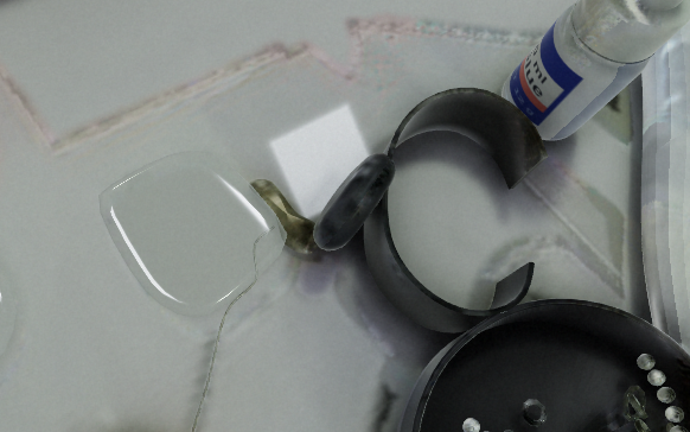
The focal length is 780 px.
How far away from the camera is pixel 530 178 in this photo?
257 mm

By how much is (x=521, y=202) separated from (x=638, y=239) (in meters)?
0.040

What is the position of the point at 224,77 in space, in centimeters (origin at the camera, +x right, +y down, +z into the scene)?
(-3.8, -4.4, 24.9)

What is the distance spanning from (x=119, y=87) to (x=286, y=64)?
0.175 ft

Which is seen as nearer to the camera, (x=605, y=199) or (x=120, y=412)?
(x=120, y=412)

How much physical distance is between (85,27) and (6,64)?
2.7cm

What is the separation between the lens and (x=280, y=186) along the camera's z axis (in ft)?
0.787

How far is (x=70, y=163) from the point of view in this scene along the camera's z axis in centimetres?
23.0

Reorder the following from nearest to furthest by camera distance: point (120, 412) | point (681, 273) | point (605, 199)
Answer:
point (120, 412), point (681, 273), point (605, 199)

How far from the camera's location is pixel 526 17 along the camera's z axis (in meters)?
0.277

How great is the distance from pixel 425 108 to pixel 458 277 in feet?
0.171

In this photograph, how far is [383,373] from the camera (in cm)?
22.7

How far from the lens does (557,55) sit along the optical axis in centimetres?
22.7

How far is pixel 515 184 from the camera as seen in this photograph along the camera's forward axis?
0.250 m

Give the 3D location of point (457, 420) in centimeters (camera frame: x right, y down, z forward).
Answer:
(3.1, 5.8, 22.1)

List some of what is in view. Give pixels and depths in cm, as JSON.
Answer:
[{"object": "small glue bottle", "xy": [550, 77], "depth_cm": 23.4}]

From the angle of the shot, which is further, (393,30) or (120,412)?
(393,30)

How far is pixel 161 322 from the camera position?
220 mm
